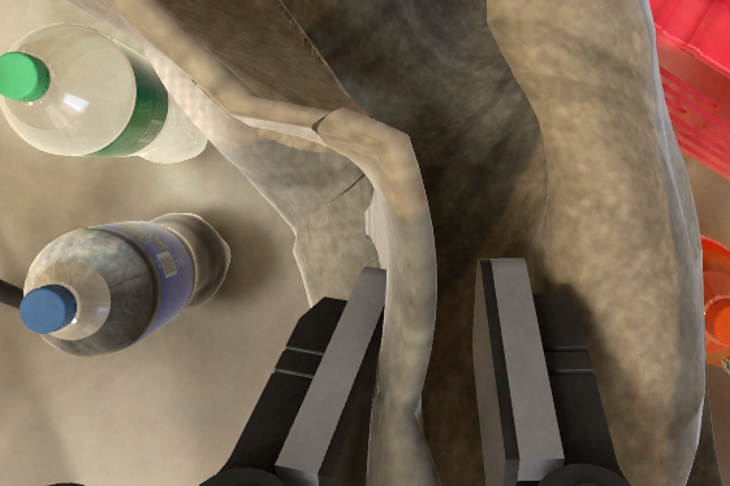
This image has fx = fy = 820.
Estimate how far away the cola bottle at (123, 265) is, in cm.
59.9
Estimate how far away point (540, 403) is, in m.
0.098
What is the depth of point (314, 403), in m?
0.098
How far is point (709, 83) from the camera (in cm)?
49.4
